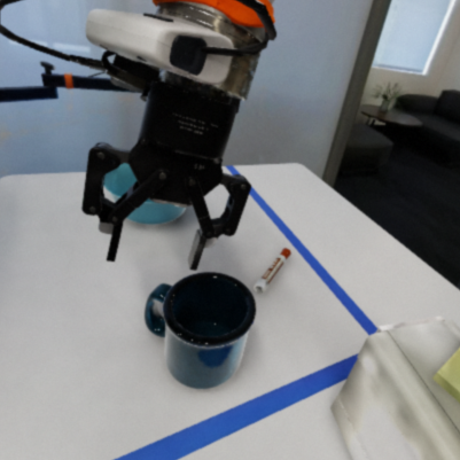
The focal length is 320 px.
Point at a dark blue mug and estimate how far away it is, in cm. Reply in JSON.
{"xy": [190, 334], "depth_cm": 32.4}
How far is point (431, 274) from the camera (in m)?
0.647
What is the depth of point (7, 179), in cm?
65.0
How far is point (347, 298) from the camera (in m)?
0.542
